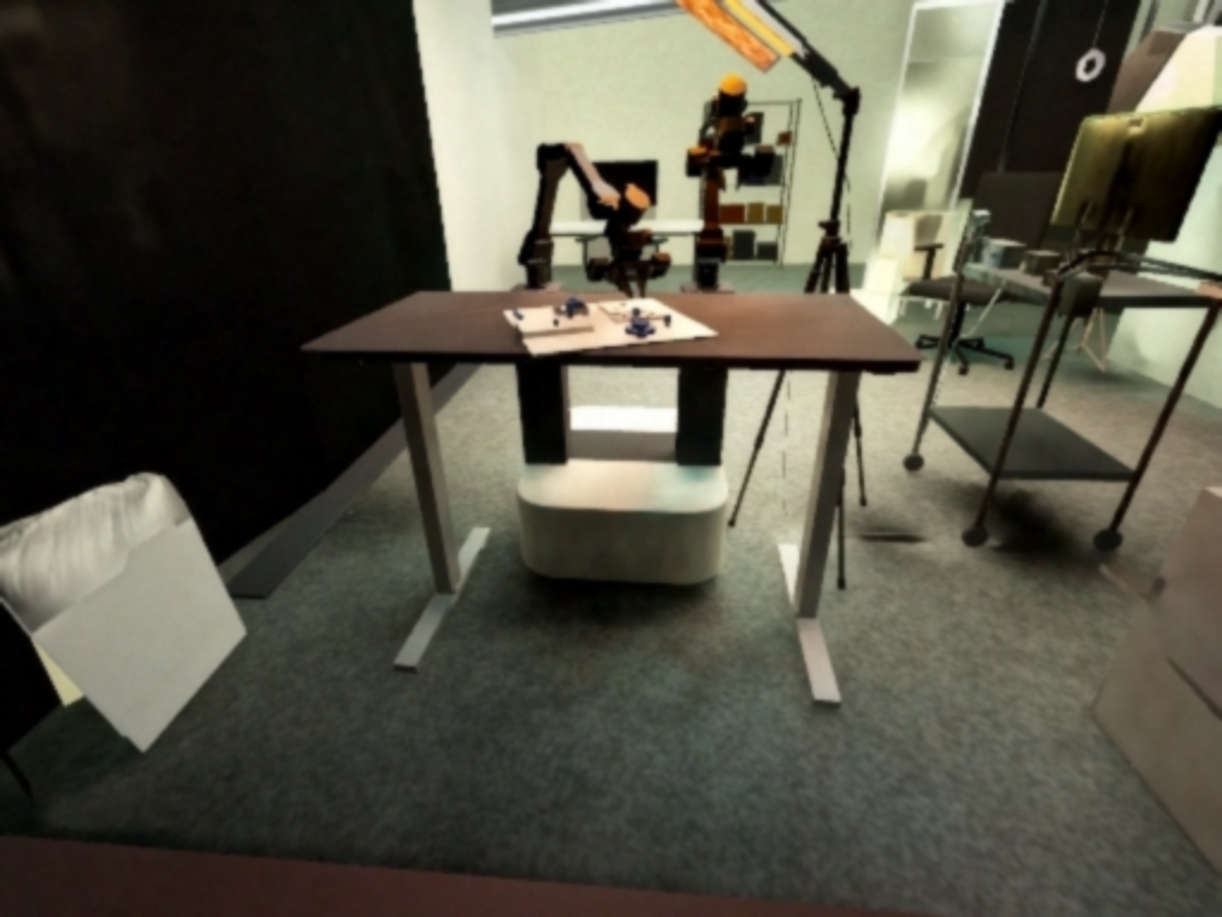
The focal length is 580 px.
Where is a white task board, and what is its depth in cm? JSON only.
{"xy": [581, 330], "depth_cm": 118.9}
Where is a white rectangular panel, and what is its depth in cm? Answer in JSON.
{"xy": [91, 595], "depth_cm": 124.2}
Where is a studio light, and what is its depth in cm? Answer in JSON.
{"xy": [786, 29], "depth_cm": 124.2}
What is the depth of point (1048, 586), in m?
1.764
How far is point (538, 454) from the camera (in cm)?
188.1
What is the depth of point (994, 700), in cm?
139.4
